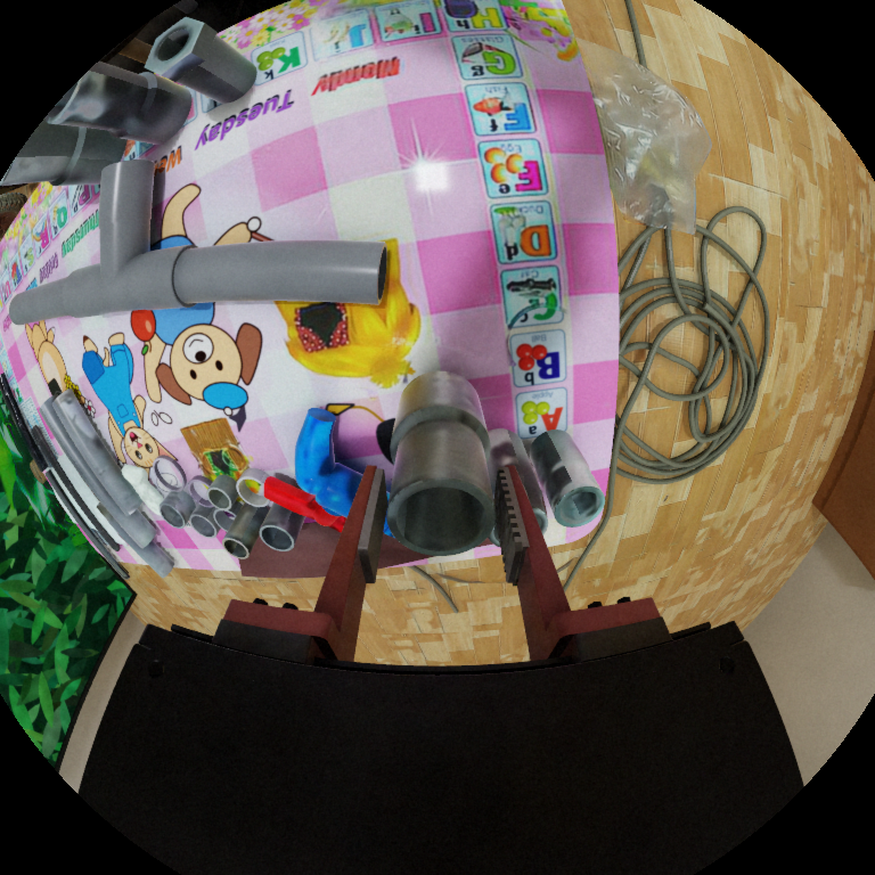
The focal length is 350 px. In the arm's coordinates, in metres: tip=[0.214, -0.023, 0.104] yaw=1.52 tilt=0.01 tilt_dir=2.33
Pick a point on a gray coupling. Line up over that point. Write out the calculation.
Gray coupling: at (236, 96)
Spot straight below the gripper: (439, 394)
Offset right in the image: about -0.116 m
Offset up in the image: about 0.200 m
Image right, in the arm's axes = (cos(yaw), sin(yaw)) = (cos(1.52), sin(1.52)) = (0.051, 0.999)
Image up, in the arm's axes = (-sin(yaw), cos(yaw)) = (-0.999, 0.051)
Move = offset right * image right + offset up * image up = -0.116 * (0.051, 0.999) + 0.200 * (-0.999, 0.051) = (-0.206, -0.106) m
Target = tip + move = (0.214, -0.023) + (-0.206, -0.106) = (0.008, -0.129) m
Length of the move = sqrt((-0.206)^2 + (-0.106)^2) = 0.232 m
Lined up before the move (within 0.02 m)? 0.232 >= 0.02, so no
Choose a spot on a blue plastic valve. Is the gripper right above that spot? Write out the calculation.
Blue plastic valve: at (320, 496)
Spot straight below the gripper: (439, 394)
Offset right in the image: about -0.076 m
Offset up in the image: about -0.056 m
Image right, in the arm's axes = (cos(yaw), sin(yaw)) = (cos(1.52), sin(1.52)) = (0.051, 0.999)
Image up, in the arm's axes = (-sin(yaw), cos(yaw)) = (-0.999, 0.051)
Move = offset right * image right + offset up * image up = -0.076 * (0.051, 0.999) + (-0.056) * (-0.999, 0.051) = (0.052, -0.079) m
Target = tip + move = (0.214, -0.023) + (0.052, -0.079) = (0.266, -0.102) m
Length of the move = sqrt(0.052^2 + (-0.079)^2) = 0.095 m
Lined up (within 0.02 m)? 0.095 >= 0.02, so no
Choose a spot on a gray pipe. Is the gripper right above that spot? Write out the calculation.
Gray pipe: at (283, 261)
Spot straight below the gripper: (439, 394)
Offset right in the image: about -0.073 m
Offset up in the image: about 0.086 m
Image right, in the arm's axes = (cos(yaw), sin(yaw)) = (cos(1.52), sin(1.52)) = (0.051, 0.999)
Image up, in the arm's axes = (-sin(yaw), cos(yaw)) = (-0.999, 0.051)
Move = offset right * image right + offset up * image up = -0.073 * (0.051, 0.999) + 0.086 * (-0.999, 0.051) = (-0.090, -0.069) m
Target = tip + move = (0.214, -0.023) + (-0.090, -0.069) = (0.124, -0.092) m
Length of the move = sqrt((-0.090)^2 + (-0.069)^2) = 0.113 m
Lined up (within 0.02 m)? 0.113 >= 0.02, so no
